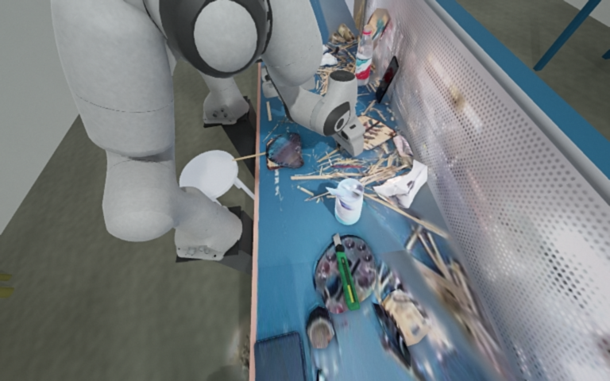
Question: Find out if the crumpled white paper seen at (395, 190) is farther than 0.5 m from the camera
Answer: Yes

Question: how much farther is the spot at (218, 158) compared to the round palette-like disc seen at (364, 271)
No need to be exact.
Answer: Compared with the round palette-like disc seen at (364, 271), the spot at (218, 158) is farther from the lens by 0.69 m.

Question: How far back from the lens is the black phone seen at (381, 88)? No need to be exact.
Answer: The estimated depth of the black phone seen at (381, 88) from the camera is 0.88 m.

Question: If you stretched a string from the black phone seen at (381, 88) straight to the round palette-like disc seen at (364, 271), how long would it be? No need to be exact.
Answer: The actual distance between the black phone seen at (381, 88) and the round palette-like disc seen at (364, 271) is close to 0.74 m.

